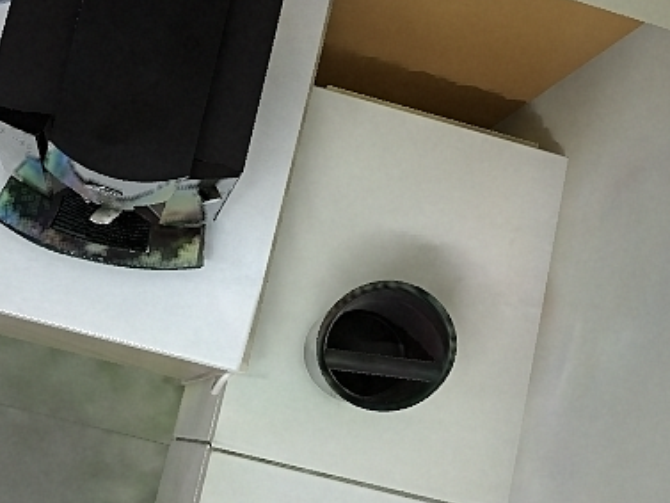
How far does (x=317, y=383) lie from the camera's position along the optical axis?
1.59 m

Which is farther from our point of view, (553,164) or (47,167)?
(553,164)

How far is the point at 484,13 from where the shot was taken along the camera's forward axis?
1.69 metres

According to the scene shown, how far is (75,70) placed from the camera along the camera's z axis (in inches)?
44.13

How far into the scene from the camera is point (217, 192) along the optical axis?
119.1 cm

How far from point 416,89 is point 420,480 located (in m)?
0.77

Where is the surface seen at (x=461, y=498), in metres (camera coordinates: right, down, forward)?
(0.184, 0.362, 1.637)

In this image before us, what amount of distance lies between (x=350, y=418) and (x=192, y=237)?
385 millimetres

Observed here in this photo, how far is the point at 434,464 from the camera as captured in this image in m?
1.64

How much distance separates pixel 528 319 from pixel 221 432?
0.50 m

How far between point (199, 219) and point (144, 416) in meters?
0.95

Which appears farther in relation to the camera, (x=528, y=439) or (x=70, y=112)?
(x=528, y=439)

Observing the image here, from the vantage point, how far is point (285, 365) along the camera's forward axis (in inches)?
63.14

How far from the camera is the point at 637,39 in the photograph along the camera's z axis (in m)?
1.63

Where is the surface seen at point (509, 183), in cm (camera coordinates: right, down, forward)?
(27.1, -10.6, 173.4)

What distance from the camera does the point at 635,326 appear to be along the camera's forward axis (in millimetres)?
1416

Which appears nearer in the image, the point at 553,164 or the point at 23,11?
the point at 23,11
